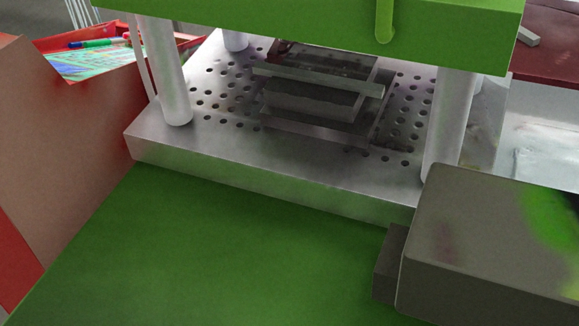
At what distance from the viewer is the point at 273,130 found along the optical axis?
0.729 metres

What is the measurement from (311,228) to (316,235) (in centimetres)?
1.1

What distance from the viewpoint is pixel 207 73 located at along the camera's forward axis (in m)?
0.831

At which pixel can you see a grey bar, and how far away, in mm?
(334, 81), 708 mm

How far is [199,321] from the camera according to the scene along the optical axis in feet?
1.942

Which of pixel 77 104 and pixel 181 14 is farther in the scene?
pixel 77 104

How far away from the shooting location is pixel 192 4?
0.558 m

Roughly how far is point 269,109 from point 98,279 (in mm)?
299

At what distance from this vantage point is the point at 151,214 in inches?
27.72

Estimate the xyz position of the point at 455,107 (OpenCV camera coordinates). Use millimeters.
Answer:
(168, -56, 551)

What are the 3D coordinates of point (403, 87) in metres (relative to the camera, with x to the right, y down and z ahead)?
(0.163, -0.108, 0.778)

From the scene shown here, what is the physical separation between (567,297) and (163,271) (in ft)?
1.392

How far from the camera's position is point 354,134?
26.91 inches

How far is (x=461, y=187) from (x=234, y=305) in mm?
274

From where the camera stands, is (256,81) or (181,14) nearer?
(181,14)

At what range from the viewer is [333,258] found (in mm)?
639

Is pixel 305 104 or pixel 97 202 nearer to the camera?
pixel 305 104

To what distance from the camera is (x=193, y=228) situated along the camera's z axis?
0.683 meters
